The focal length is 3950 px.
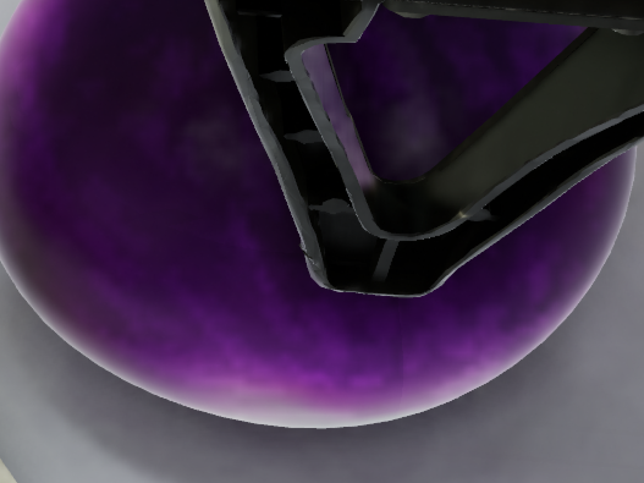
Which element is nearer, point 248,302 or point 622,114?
point 622,114

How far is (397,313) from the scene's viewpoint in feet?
1.516

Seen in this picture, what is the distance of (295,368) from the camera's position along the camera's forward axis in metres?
0.464

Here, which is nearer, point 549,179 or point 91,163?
point 549,179

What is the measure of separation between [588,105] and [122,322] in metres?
0.091

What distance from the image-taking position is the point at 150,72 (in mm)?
466

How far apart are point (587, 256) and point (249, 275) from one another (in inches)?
1.73

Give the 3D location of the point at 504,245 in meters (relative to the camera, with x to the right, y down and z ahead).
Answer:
(0.021, 0.000, 0.465)

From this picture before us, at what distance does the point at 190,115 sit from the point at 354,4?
99 mm

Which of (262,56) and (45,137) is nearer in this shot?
(262,56)

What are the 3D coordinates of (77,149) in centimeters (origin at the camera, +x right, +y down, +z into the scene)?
(-2.9, -1.1, 46.8)

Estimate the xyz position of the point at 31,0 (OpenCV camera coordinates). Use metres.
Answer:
(-0.036, -0.030, 0.487)

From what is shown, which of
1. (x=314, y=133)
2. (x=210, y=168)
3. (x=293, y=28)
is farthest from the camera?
(x=210, y=168)

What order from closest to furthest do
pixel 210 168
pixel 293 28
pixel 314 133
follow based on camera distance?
pixel 293 28
pixel 314 133
pixel 210 168

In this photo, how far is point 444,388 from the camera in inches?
18.62

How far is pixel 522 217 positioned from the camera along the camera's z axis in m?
0.414

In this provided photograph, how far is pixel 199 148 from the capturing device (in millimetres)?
461

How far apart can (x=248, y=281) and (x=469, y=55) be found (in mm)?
38

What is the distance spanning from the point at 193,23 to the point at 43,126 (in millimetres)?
22

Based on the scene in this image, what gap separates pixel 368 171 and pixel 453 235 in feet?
0.049

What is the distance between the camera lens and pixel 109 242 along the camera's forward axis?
0.465 meters

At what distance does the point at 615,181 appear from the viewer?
1.574ft

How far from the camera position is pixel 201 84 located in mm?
463
